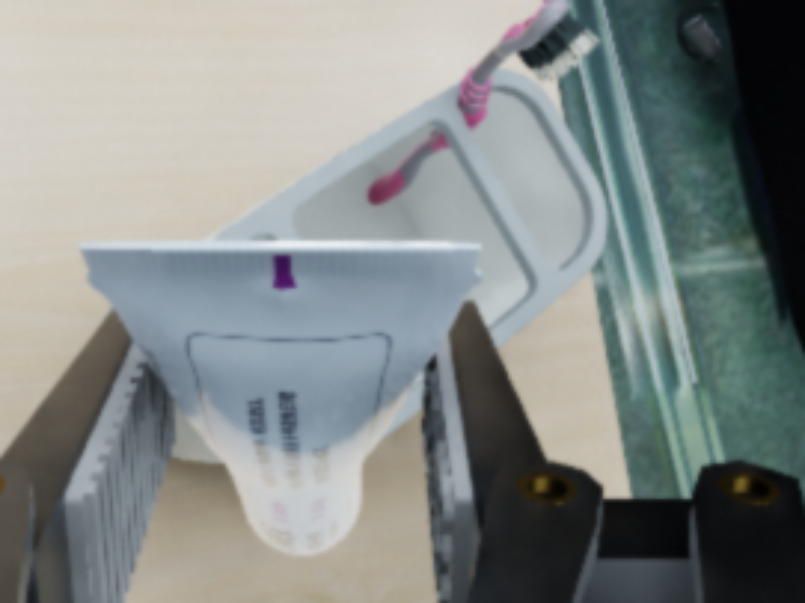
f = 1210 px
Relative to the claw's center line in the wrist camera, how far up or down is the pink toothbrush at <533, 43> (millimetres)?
Should be 20 millimeters up.
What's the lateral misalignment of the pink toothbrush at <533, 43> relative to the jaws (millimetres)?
Maybe 57 millimeters to the right.
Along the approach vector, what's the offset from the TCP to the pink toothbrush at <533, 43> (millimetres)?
Still 177 millimeters.
